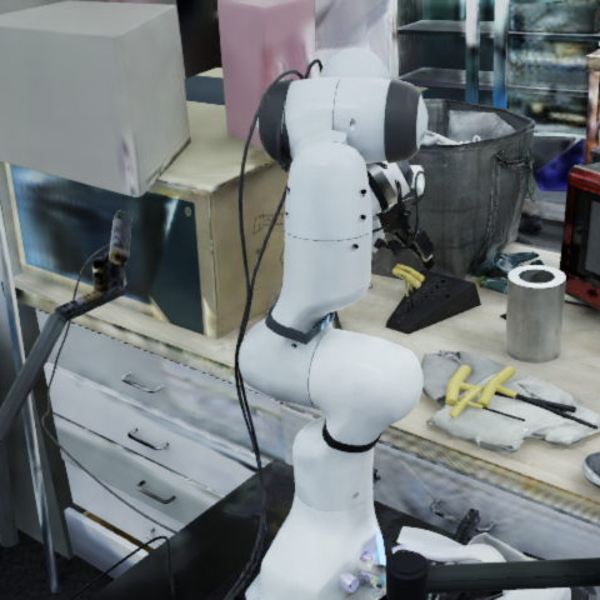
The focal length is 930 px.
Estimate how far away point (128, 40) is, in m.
1.655
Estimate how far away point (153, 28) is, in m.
1.779
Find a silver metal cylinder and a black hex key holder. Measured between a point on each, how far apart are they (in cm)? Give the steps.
Silver metal cylinder: at (538, 311), depth ≈ 165.9 cm
Black hex key holder: at (443, 305), depth ≈ 188.3 cm
Offset in the image plane ≈ 12.4 cm
Depth offset = 188.3 − 165.9 = 22.4 cm
Total distance = √(offset in the image plane² + depth offset²) = √(12.4² + 22.4²) = 25.6 cm
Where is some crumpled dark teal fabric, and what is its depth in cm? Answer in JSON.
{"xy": [508, 264], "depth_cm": 199.3}
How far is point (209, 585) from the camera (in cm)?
141.8
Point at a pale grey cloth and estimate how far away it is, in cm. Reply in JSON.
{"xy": [485, 421], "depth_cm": 149.1}
